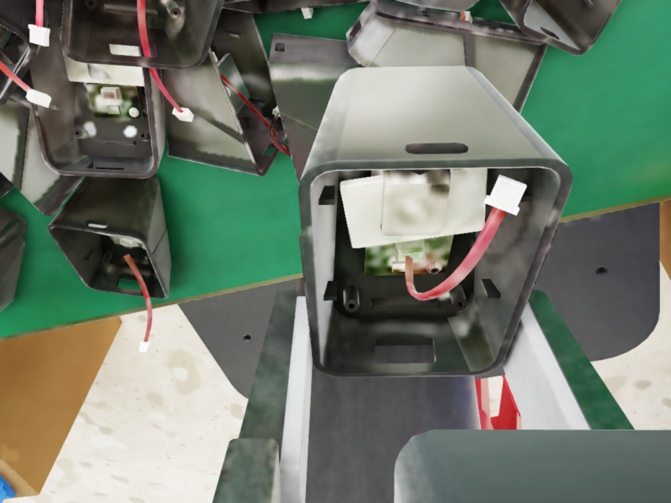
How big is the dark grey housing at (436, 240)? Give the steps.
Real size ~ 6.7 cm
Endpoints: (434, 66), (438, 376)
Size in pixels = sqrt((438 - 434)**2 + (376 - 66)**2) = 310 px
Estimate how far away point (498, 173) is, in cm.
11.8
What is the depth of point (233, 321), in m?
0.815
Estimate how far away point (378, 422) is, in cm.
38.9
